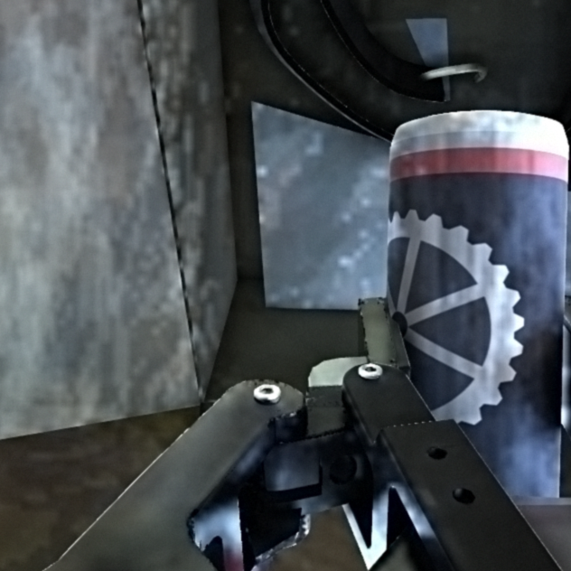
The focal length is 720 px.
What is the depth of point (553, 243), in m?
0.146
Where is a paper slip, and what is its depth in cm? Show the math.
Location: (435, 51)
Endpoints: (426, 18), (428, 66)
Size in pixels = √((428 − 426)² + (66 − 18)²) = 48 px
Real size ≈ 2.5 cm
Depth = focal length × real size ÷ size in pixels = 720 × 2.5 ÷ 48 = 37.5 cm
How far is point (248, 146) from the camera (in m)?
0.424
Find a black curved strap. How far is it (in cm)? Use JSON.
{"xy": [373, 60], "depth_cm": 37.6}
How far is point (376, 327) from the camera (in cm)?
15.2
